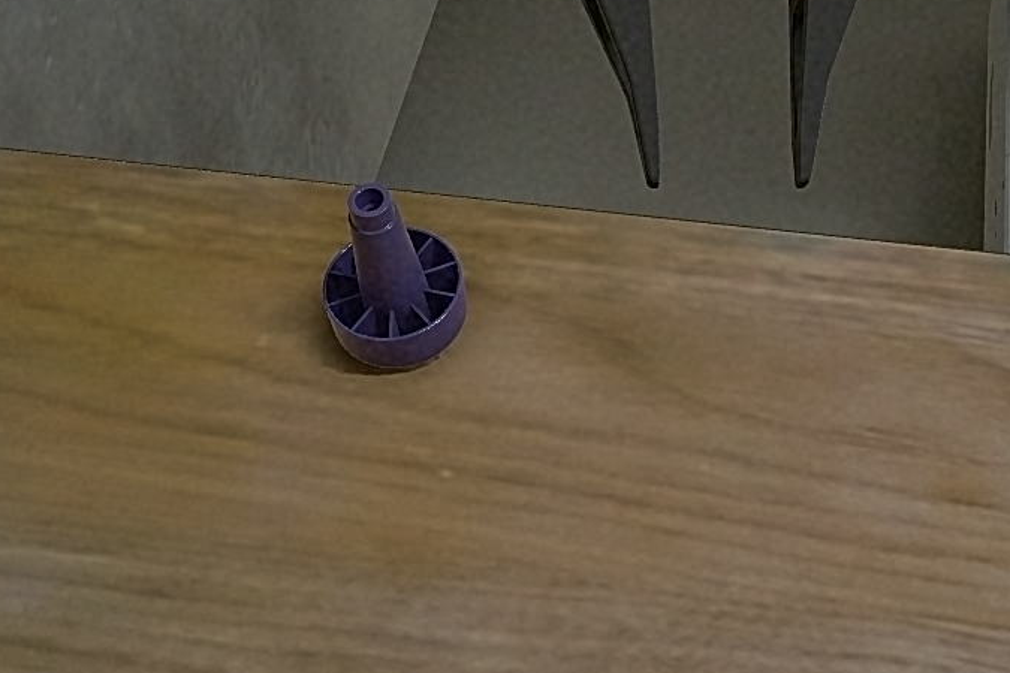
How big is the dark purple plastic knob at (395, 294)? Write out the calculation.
Actual size ≈ 3.8 cm
Opposite edges: (374, 365), (416, 228)
Apparent size = √((416 − 374)² + (365 − 228)²) = 143 px
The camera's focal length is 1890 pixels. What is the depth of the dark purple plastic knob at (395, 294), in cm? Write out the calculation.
Depth = focal length × actual size ÷ apparent size = 1890 × 3.8 ÷ 143 = 50.2 cm
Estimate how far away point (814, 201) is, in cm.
161.5
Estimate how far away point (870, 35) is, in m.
1.725
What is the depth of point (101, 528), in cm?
46.5
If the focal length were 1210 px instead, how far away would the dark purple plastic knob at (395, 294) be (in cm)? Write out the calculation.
Depth = focal length × actual size ÷ apparent size = 1210 × 3.8 ÷ 143 = 32.2 cm
